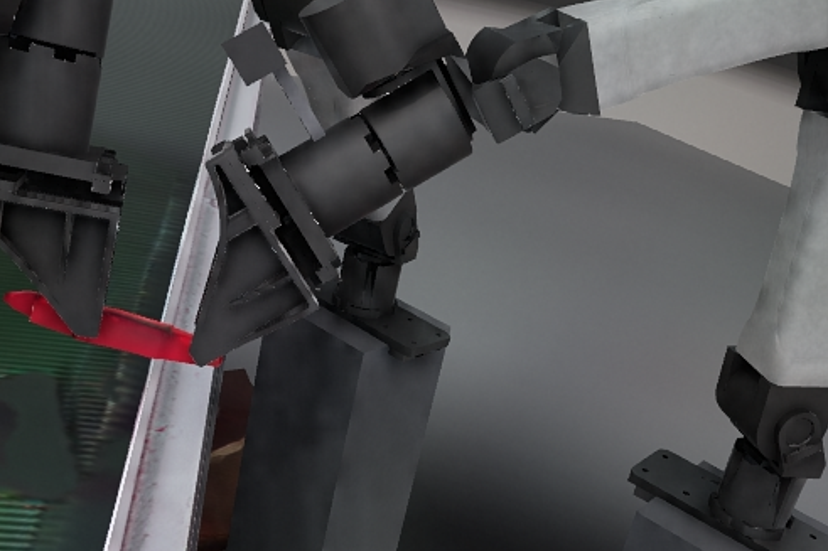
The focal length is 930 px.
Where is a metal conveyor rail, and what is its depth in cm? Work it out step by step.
Position in the image: (176, 457)
Edges: (130, 506), (192, 518)
Span in the image = √((192 - 130)² + (518 - 506)²) = 63 px
Actual span ≈ 3.8 cm
Distance = focal length · actual span / span in the image = 930 · 3.8 / 63 = 56.1 cm
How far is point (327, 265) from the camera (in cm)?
53.6
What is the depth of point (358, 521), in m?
1.02
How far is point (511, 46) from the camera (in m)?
0.53
